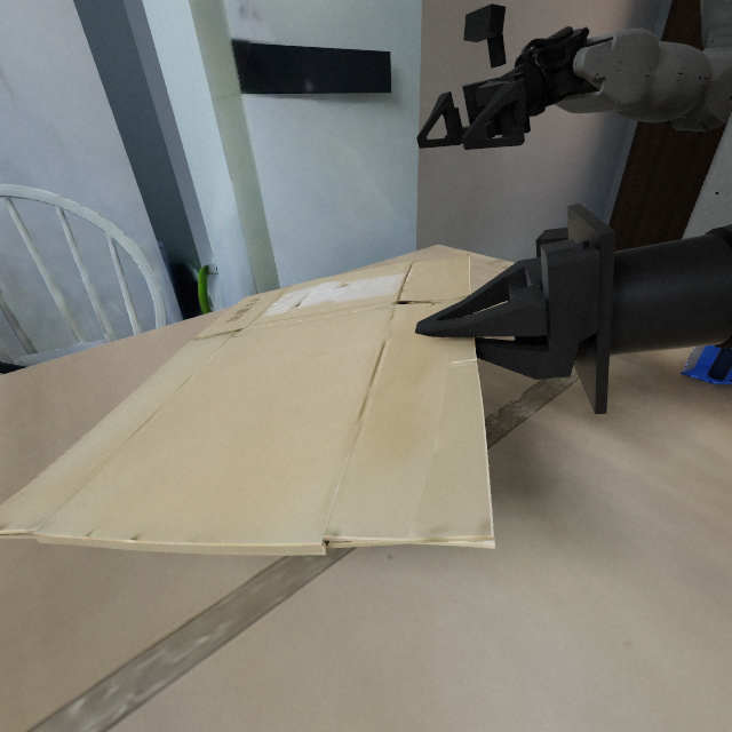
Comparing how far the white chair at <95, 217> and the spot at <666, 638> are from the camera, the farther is the white chair at <95, 217>.
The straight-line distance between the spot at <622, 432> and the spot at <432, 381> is 9.1 inches.
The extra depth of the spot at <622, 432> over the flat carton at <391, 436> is 6.4 inches.
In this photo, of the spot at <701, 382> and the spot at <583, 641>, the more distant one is the spot at <701, 382>.
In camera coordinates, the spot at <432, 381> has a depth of 7.6 inches.
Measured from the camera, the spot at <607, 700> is 7.0 inches away.
